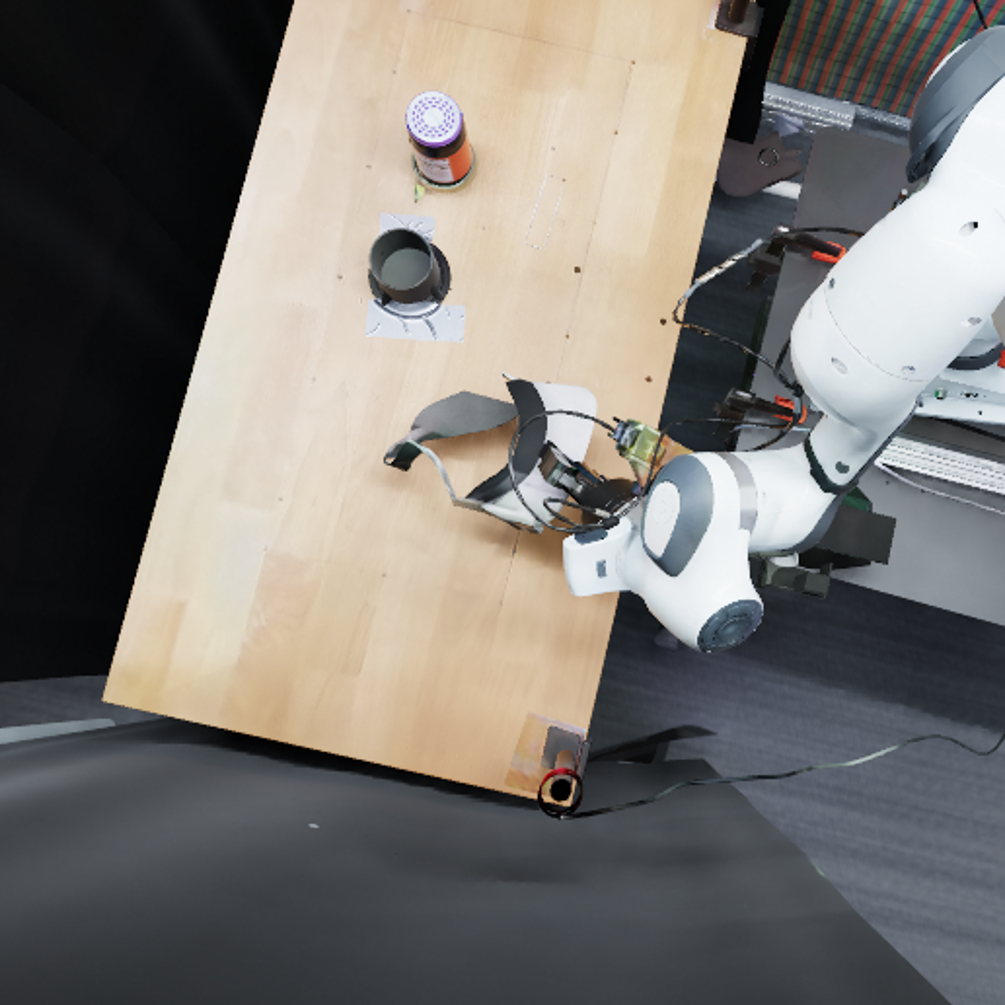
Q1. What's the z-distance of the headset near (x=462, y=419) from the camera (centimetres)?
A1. Roughly 131 centimetres.

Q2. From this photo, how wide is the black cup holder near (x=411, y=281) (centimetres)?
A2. Roughly 10 centimetres.

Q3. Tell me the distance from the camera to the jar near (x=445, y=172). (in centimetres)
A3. Roughly 136 centimetres.

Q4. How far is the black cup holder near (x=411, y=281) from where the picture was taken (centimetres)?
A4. Roughly 140 centimetres.

